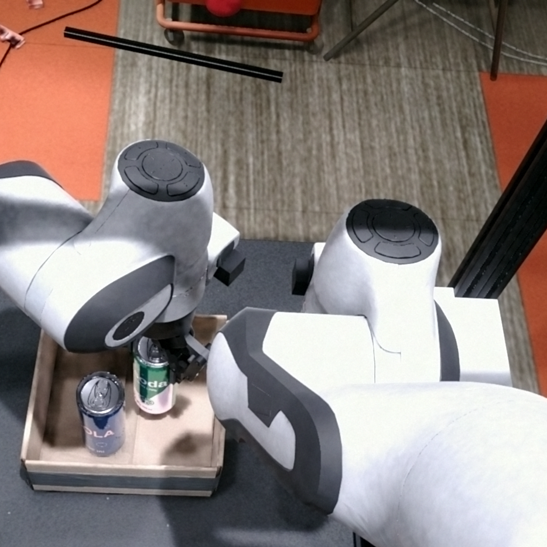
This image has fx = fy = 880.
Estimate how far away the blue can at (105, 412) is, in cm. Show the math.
Physical span ≈ 5.1 cm
Endpoints: (78, 414), (125, 412)
Span in pixels = √((125 − 78)² + (414 − 412)²) = 47 px
Depth = focal length × physical span ÷ span in pixels = 880 × 5.1 ÷ 47 = 95.5 cm
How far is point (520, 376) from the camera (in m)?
1.952
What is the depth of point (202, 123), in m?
2.243
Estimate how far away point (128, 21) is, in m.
2.404
